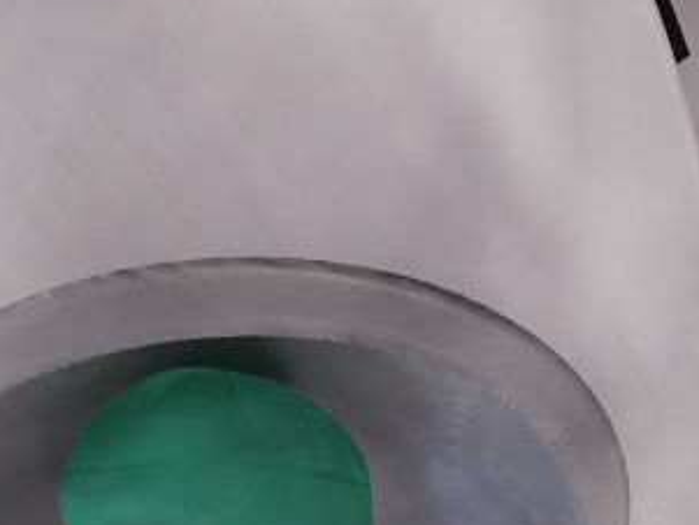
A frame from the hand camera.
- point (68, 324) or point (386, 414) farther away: point (386, 414)
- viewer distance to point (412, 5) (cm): 8
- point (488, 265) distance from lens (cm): 10
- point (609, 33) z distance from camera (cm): 9
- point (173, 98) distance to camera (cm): 8
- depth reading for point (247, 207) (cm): 9
